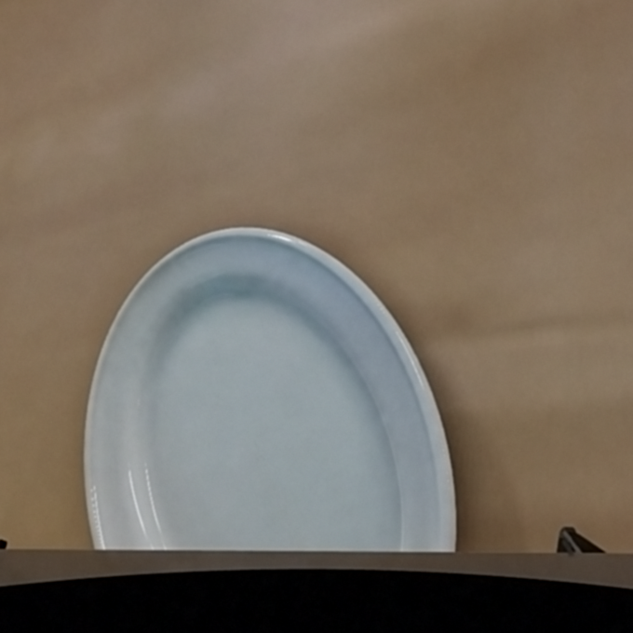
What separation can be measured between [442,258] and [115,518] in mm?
138

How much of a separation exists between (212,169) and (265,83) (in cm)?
4.2

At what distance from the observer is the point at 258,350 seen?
27.1 cm

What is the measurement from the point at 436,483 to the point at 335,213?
0.373 feet

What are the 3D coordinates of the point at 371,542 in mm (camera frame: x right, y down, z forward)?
(15, 62, 220)

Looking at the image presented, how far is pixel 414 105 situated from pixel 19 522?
0.732 ft

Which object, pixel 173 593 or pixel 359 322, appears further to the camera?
pixel 359 322

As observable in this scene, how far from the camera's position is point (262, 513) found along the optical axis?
24.6 centimetres

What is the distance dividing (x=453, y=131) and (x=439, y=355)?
0.256 ft

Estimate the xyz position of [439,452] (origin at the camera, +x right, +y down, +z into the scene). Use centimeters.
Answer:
(3.1, 3.5, 20.4)

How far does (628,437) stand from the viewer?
0.641 ft

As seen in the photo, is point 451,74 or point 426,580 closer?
point 426,580

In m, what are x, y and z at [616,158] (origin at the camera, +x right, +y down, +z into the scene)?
(0.085, -0.045, 0.224)

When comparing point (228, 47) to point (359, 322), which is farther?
point (228, 47)

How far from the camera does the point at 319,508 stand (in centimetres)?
23.4

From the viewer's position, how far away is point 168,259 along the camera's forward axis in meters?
0.298

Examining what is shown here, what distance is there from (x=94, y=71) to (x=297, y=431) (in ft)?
0.866

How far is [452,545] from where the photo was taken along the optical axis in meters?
0.194

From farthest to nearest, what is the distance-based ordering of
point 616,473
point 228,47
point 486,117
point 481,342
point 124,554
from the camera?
point 228,47 → point 486,117 → point 481,342 → point 616,473 → point 124,554

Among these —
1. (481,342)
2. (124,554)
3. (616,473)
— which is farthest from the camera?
(481,342)

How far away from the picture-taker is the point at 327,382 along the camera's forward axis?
249 millimetres

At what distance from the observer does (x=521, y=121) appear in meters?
0.248

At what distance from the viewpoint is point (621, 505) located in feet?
0.627
